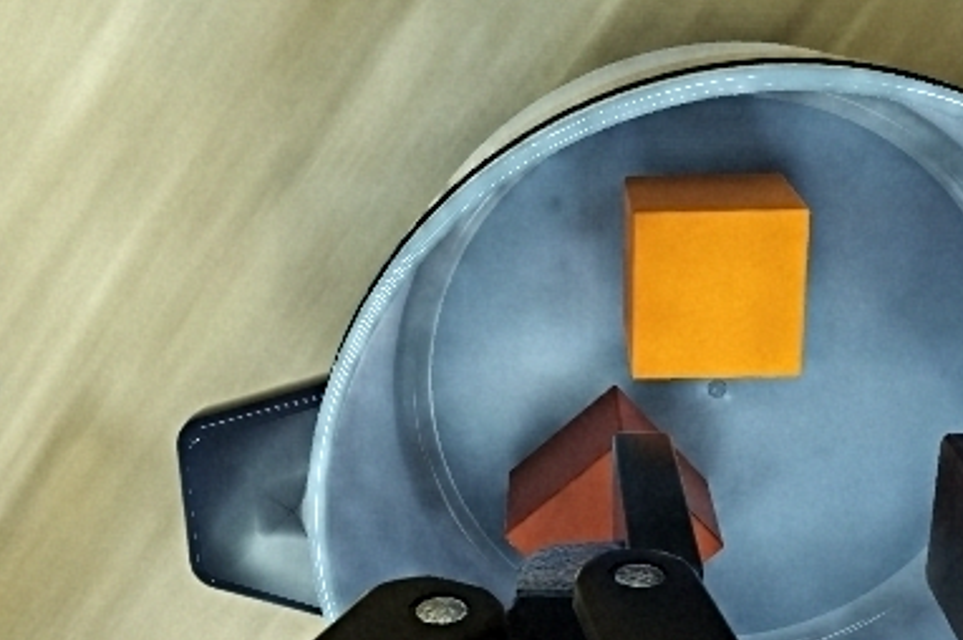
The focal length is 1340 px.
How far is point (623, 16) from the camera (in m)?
0.21
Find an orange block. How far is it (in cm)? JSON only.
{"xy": [744, 270], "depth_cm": 19.9}
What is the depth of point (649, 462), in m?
0.16
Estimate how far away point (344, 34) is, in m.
0.21
